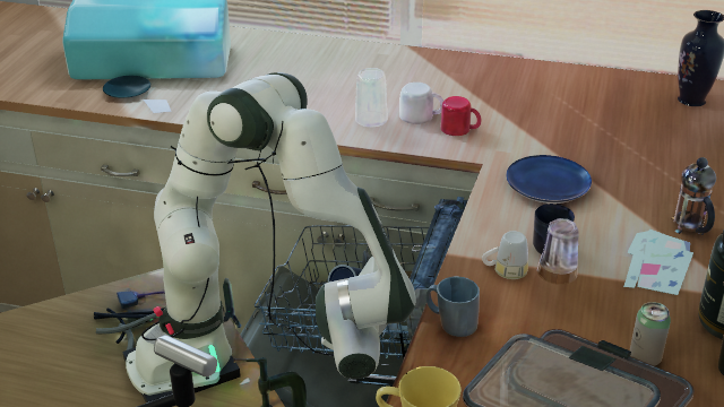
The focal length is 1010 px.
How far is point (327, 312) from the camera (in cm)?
181.8
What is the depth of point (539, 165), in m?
2.549
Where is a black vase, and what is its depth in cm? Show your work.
Pixel: (705, 48)
Endpoints: (700, 10), (700, 105)
Size in the image = 105 - 10 = 95 px
Actual size: about 26.7 cm
Depth = focal length * actual size / size in the image = 1010 * 26.7 / 95 = 283.9 cm
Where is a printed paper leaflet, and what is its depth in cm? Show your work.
Pixel: (657, 253)
Endpoints: (632, 257), (688, 266)
Size in the image = sqrt((688 - 632)^2 + (266 - 257)^2) = 57 px
Actual size: about 12.2 cm
Depth = focal length * actual size / size in the image = 1010 * 12.2 / 57 = 216.2 cm
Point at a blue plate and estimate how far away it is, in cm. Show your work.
Pixel: (532, 182)
Endpoints: (506, 179), (591, 179)
Size in the image = 591 - 506 = 85 px
Actual size: about 20.8 cm
Depth = focal length * actual size / size in the image = 1010 * 20.8 / 85 = 247.2 cm
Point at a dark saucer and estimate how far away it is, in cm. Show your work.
Pixel: (123, 83)
Endpoints: (103, 87), (150, 87)
Size in the image = 150 - 103 = 47 px
Actual size: about 13.5 cm
Depth = focal length * actual size / size in the image = 1010 * 13.5 / 47 = 290.1 cm
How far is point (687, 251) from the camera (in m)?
2.263
